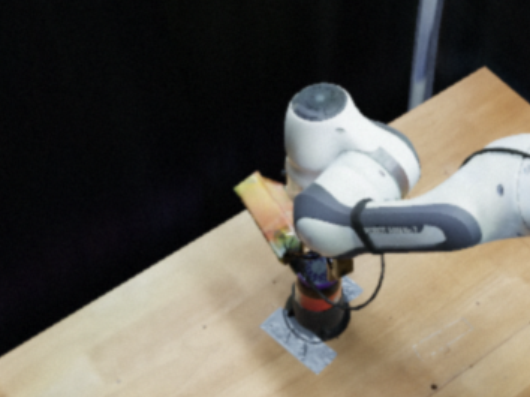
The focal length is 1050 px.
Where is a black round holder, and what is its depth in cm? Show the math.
Pixel: (337, 318)
Edge pixels: (287, 300), (344, 330)
Span in pixels = √((344 - 287)² + (330 - 300)²) = 64 px
Real span ≈ 10.4 cm
Depth = focal length · real span / span in pixels = 1050 · 10.4 / 64 = 170.6 cm
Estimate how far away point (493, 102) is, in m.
1.954
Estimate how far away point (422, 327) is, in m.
1.673
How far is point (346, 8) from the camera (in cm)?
207.8
